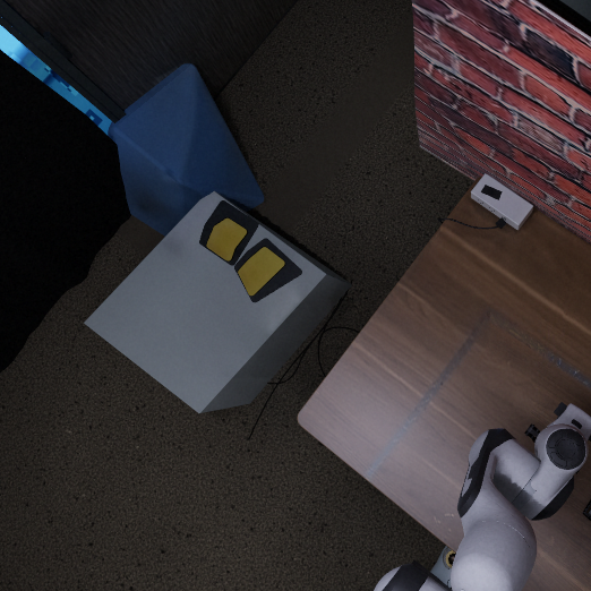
Any idea how far pixel (152, 428) is from pixel (299, 79), in m? Roughly is fine. Digits only.
1.3

Pixel (19, 275) and pixel (99, 16): which one is nearer to the camera?
pixel (99, 16)

If you measured from the camera, would pixel (299, 79) or pixel (196, 409) be closer?
pixel (196, 409)

Between pixel (196, 409) and pixel (99, 16), how far is it, in m? Roughly is fine. Digits only.
1.2

For this image, determine the depth of pixel (328, 531). Use m. Roughly is fine. Digits only.
2.7

If I drew a straight line from pixel (19, 275) to pixel (181, 428), how long would it be, in m? Roughly is fine. Digits only.
0.7

what depth is pixel (152, 428) at
Use m. Roughly is fine. Digits only.
2.9

Estimate the distance between the camera and pixel (181, 428). Use m. Roughly is fine. Digits only.
2.9

